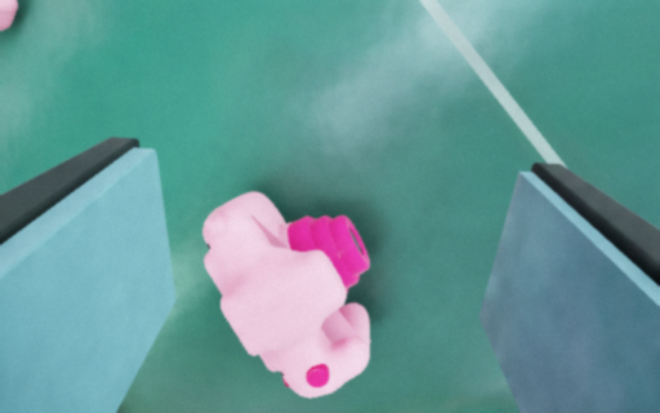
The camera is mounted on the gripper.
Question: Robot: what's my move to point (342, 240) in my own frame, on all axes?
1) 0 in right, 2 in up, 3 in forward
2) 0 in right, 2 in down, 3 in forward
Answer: 2

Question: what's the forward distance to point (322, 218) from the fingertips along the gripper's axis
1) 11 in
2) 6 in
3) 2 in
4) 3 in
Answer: 4

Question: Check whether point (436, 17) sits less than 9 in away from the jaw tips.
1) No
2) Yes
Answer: 2

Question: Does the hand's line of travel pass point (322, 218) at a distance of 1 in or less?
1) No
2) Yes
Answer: 1

